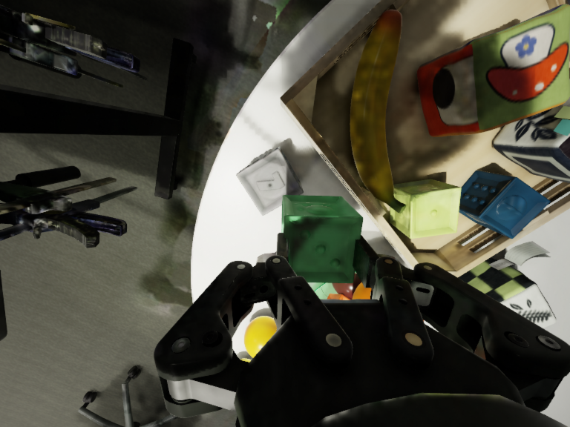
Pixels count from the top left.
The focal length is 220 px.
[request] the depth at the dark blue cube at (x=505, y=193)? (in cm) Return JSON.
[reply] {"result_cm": 24.5}
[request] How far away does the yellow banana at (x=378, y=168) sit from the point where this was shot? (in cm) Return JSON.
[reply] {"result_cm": 24.6}
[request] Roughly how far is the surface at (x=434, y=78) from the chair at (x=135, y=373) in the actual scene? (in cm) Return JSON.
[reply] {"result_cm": 193.2}
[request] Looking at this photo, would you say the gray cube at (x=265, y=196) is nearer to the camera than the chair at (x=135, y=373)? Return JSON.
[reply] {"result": true}
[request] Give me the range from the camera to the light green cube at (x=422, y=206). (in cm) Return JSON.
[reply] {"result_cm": 25.0}
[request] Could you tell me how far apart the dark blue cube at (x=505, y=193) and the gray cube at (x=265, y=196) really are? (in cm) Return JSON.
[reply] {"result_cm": 26.4}
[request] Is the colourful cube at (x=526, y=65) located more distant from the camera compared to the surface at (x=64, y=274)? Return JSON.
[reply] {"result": false}
